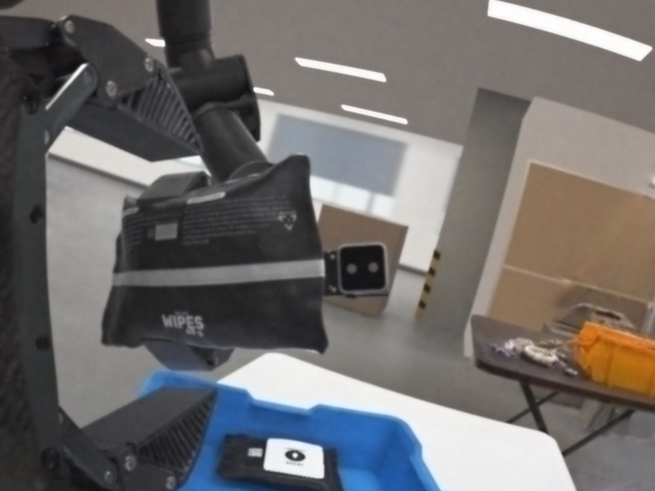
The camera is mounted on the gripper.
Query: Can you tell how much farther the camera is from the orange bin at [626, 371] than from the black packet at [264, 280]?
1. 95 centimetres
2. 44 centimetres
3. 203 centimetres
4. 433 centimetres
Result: 1. 95 centimetres
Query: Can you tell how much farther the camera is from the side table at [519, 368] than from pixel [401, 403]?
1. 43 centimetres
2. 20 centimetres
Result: 1. 43 centimetres
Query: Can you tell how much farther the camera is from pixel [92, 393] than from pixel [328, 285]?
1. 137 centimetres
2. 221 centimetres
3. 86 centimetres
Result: 1. 137 centimetres
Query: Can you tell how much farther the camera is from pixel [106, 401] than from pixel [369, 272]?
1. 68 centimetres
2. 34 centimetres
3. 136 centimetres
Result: 3. 136 centimetres
